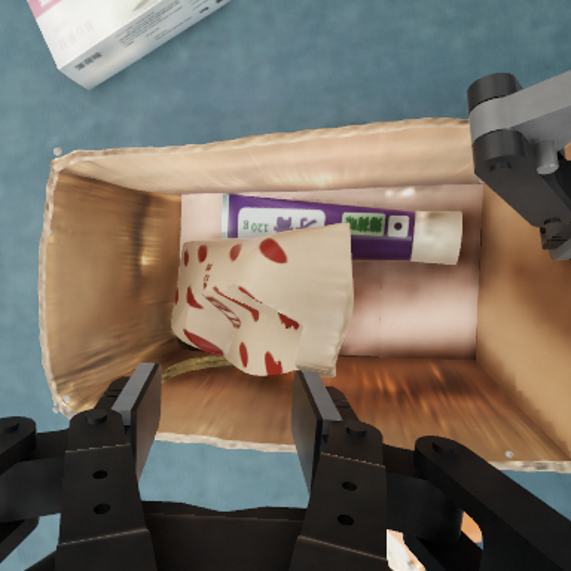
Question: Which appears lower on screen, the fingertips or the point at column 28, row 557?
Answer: the point at column 28, row 557

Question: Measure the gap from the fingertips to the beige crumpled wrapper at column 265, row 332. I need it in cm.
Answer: 11 centimetres

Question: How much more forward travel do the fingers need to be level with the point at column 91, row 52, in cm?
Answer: 21 centimetres

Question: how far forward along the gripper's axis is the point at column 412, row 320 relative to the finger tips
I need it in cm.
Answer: 18 centimetres

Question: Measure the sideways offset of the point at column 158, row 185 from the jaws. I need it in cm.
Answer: 4 centimetres left

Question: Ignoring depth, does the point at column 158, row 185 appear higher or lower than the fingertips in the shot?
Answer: higher

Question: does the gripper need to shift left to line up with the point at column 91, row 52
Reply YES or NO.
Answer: YES

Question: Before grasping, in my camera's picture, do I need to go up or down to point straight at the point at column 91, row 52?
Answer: up

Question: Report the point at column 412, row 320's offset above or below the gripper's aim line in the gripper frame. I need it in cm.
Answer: 2 centimetres down

